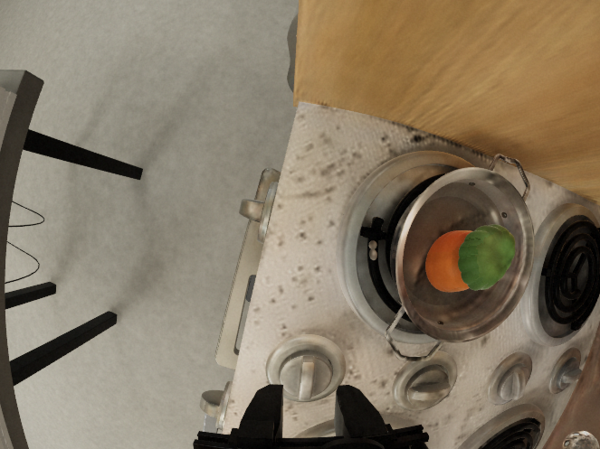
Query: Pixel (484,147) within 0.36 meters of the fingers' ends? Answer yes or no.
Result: Yes
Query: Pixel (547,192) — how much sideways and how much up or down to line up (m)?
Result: 0.214 meters to the right; 0.121 meters up
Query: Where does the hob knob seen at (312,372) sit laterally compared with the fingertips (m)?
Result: 0.004 meters to the right
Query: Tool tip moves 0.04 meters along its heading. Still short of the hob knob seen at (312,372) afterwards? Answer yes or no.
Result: No
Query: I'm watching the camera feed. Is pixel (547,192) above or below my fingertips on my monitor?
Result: Above
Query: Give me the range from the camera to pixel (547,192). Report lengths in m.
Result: 0.193 meters
